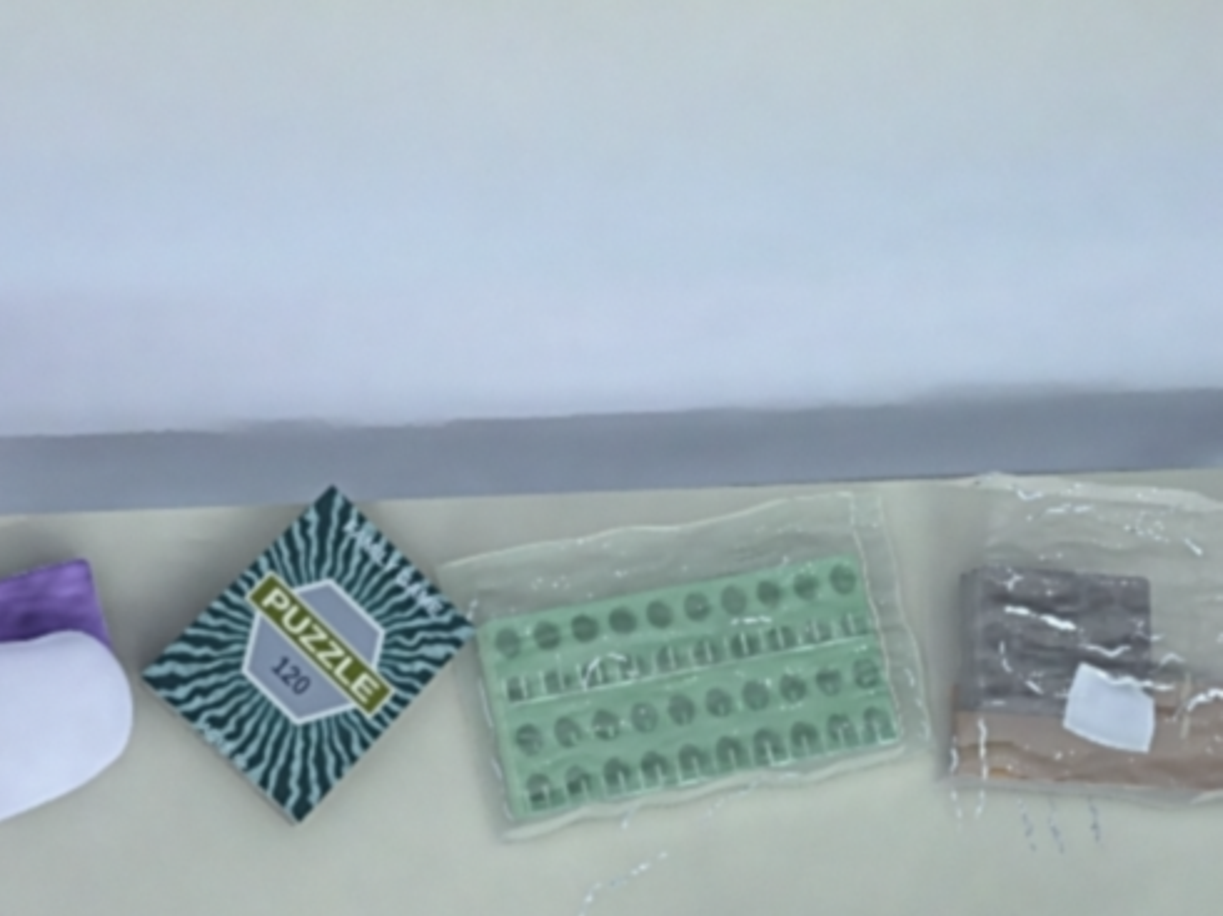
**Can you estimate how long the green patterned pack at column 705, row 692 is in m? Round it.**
Best guess, 0.3 m.

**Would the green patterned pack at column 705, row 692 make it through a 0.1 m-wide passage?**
nope

